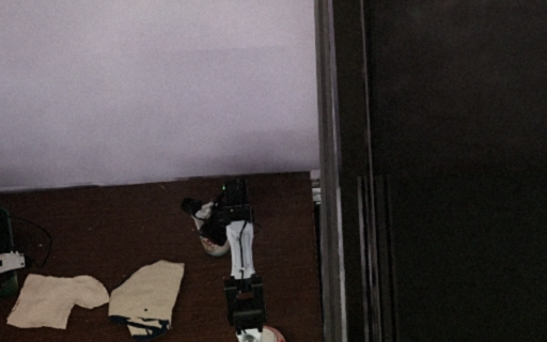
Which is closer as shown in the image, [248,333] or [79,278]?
[248,333]

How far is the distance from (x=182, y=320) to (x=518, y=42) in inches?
44.01

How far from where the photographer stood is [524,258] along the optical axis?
440.7 centimetres

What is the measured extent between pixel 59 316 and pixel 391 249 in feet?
2.908

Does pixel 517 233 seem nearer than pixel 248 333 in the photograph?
No

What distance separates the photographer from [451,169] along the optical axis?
461.8 cm

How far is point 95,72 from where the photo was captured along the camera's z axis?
4203 millimetres

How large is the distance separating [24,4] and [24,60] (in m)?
0.221

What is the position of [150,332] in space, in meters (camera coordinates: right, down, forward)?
(-0.318, 0.417, 4.350)

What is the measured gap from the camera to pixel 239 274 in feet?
13.074

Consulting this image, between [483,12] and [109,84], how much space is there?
0.953 metres

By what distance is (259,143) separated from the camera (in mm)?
4484

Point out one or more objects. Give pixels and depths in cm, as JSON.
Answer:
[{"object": "cream navy slab", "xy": [153, 306], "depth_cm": 438.5}, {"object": "plain cream slab", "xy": [46, 310], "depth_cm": 441.4}]

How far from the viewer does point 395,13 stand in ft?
13.226

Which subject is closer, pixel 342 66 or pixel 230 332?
pixel 230 332

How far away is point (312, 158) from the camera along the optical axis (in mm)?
4548

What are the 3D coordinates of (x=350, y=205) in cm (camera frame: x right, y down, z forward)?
(24.8, 11.1, 541.7)

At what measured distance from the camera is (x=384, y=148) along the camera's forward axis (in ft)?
14.840
